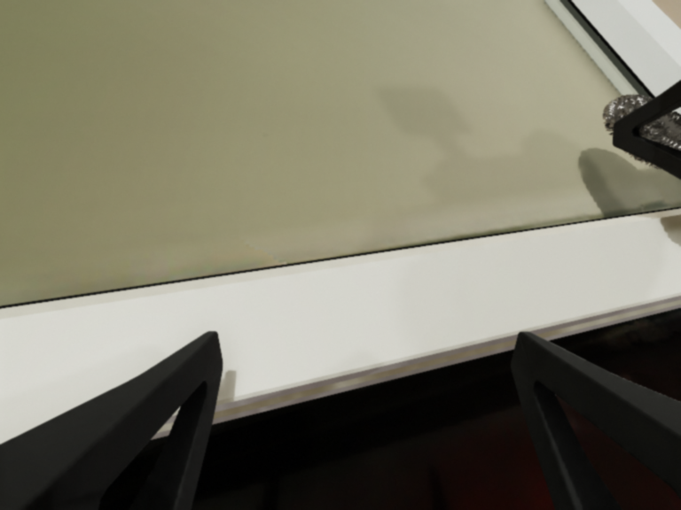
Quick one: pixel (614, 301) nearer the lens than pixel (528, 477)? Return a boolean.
True
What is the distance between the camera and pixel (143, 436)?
8.1 cm
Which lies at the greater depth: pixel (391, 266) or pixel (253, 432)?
Pixel (253, 432)
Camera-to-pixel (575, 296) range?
19.4 cm
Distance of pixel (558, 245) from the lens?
20.8 cm
